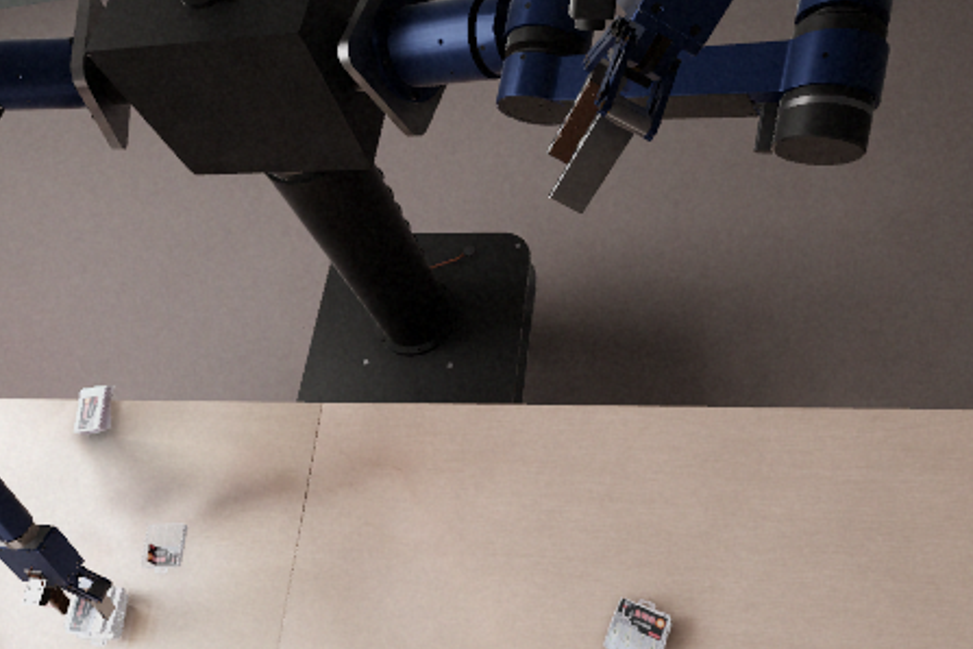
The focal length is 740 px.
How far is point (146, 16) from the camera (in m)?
0.90
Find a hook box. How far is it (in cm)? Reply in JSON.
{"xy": [630, 630], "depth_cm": 94.3}
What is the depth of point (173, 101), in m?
0.96
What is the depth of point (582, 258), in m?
2.07
